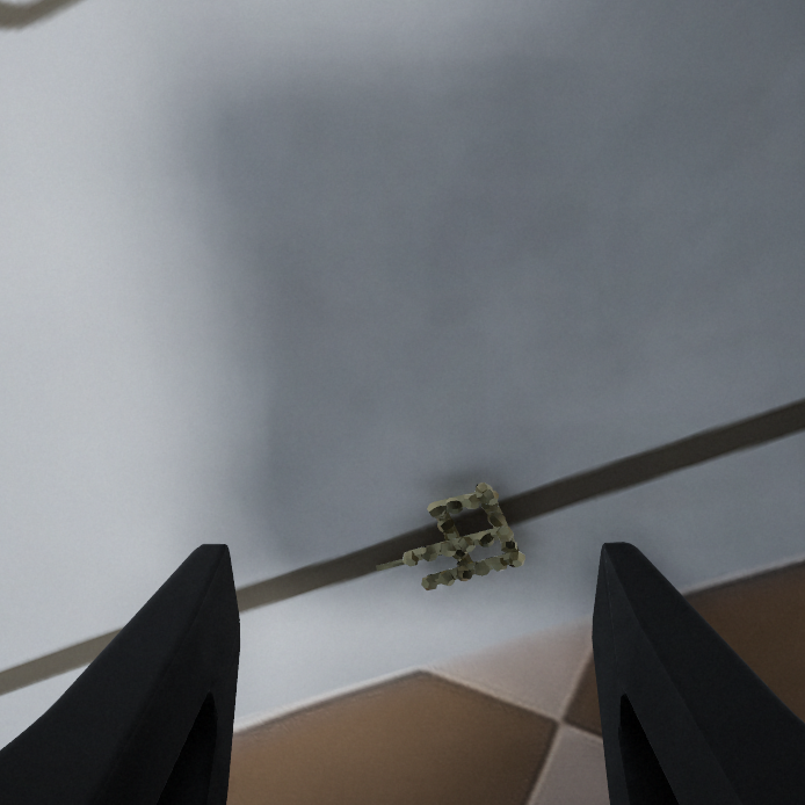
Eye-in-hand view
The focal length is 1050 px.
From the tips of the fingers, how far is it to the earring (mm)? Digits only.
21
Quick sanity check: is point (464, 579) closer than 42 millimeters to the end effector tips?
Yes.
Sideways adjustment for point (434, 550) (mm)? Digits only. Use signs: + is left.
-3
How much more must the gripper move forward for its fingers to be level with point (434, 550) (mm)? Digits only.
14
How far off are the gripper fingertips from point (468, 575) (mm)? Digits only.
20
